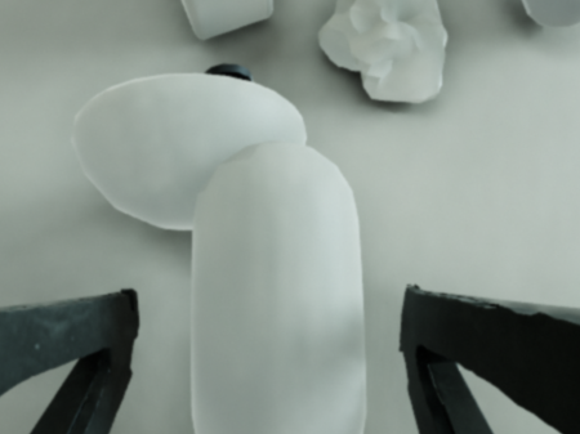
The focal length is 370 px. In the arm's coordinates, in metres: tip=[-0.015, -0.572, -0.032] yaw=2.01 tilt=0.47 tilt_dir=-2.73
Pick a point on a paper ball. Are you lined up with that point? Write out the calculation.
Paper ball: at (382, 34)
Going straight down, the gripper lands at: (270, 312)
Gap right in the picture ≈ 0.033 m
Gap up in the picture ≈ 0.082 m
Picture right, in the arm's axes = (cos(yaw), sin(yaw)) = (cos(2.01), sin(2.01)) = (-0.425, 0.905)
Picture up, in the arm's axes = (-sin(yaw), cos(yaw)) = (-0.905, -0.425)
Move = gap right × picture right + gap up × picture up = 0.033 × (-0.425, 0.905) + 0.082 × (-0.905, -0.425) = (-0.088, -0.005) m
Target = tip + move = (-0.015, -0.572) + (-0.088, -0.005) = (-0.103, -0.577) m
Length of the move = √((-0.088)² + (-0.005)²) = 0.088 m
Lined up (within 0.02 m)? 0.088 ≥ 0.02, so no
